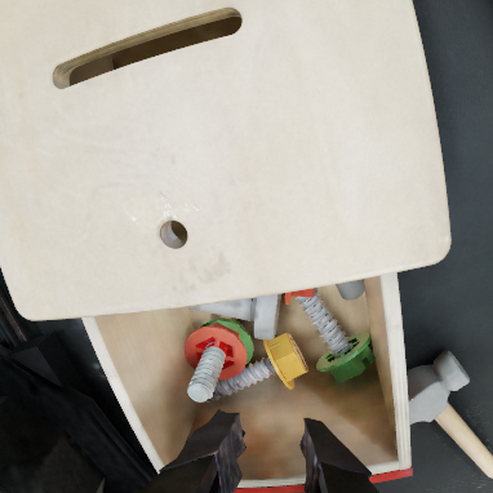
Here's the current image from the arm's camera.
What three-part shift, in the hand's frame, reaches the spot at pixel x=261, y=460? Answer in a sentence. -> It needs 0.3 inches to the left, 1.6 inches down and 0.7 inches forward.
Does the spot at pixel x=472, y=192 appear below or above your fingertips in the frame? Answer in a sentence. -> The spot at pixel x=472, y=192 appears above the fingertips in the frame.
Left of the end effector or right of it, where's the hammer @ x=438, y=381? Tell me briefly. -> Looks like right.
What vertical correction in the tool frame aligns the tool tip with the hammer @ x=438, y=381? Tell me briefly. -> The gripper should go 1.7 inches down.
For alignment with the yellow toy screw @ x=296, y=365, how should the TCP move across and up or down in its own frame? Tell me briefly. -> It's 0.4 inches to the right and 0.7 inches down.
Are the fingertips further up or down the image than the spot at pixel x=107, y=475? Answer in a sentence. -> In the image, the fingertips appear further up.
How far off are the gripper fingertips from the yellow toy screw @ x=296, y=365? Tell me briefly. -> Looks like 2.6 inches.
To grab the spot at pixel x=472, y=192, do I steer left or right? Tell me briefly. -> Right, as far as I can tell.
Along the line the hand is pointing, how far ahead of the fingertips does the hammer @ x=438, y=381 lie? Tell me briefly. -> 3.0 inches in the pointing direction.
